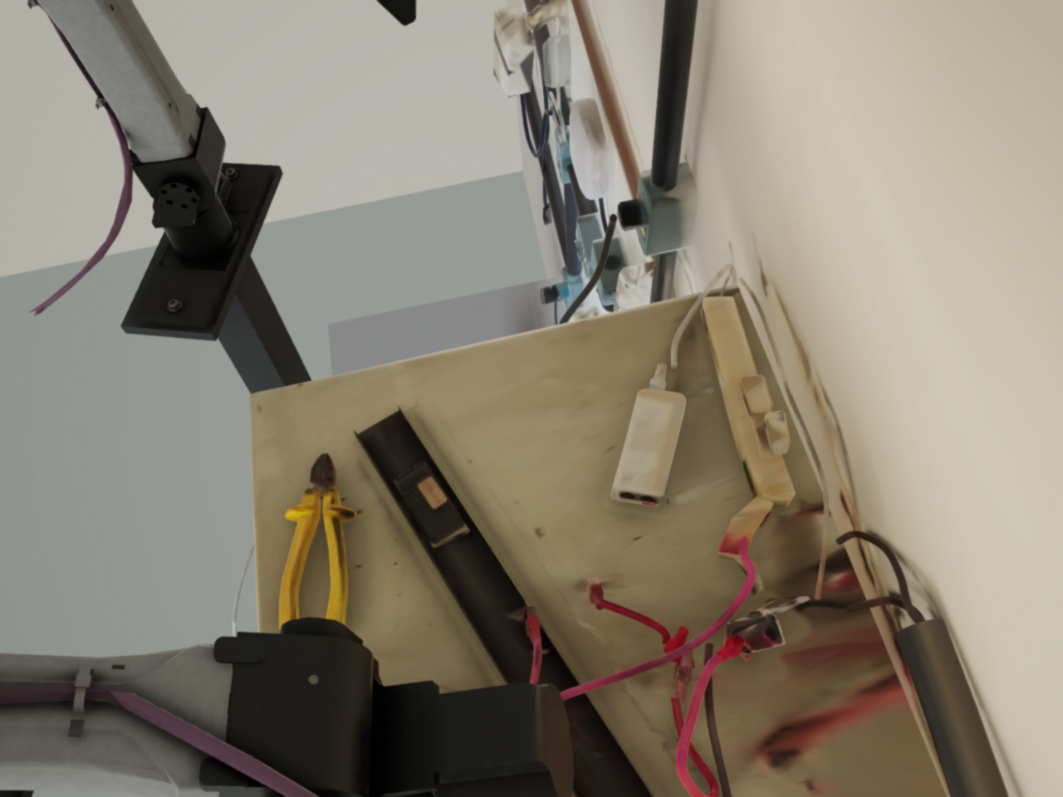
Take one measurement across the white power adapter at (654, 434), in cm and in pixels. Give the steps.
Real size ≈ 4.1 cm
Opposite edges: (628, 430), (677, 438)
Size in pixels = √((677 - 628)² + (438 - 430)²) = 50 px
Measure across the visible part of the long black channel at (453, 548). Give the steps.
Real size ≈ 4.7 cm
Opposite edges: (432, 561), (481, 532)
Size in pixels = √((481 - 432)² + (561 - 532)²) = 57 px
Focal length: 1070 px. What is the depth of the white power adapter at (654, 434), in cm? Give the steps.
Distance from the camera = focal length · real size / size in pixels = 1070 · 4.1 / 50 = 87.7 cm
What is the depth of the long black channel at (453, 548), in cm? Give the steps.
Distance from the camera = focal length · real size / size in pixels = 1070 · 4.7 / 57 = 88.2 cm
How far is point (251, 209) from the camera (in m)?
1.105
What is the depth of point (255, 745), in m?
0.444
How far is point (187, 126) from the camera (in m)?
0.947
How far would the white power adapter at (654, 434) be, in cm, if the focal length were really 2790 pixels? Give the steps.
Distance from the camera = focal length · real size / size in pixels = 2790 · 4.1 / 50 = 228.8 cm
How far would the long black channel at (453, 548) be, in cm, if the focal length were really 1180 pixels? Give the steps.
Distance from the camera = focal length · real size / size in pixels = 1180 · 4.7 / 57 = 97.3 cm
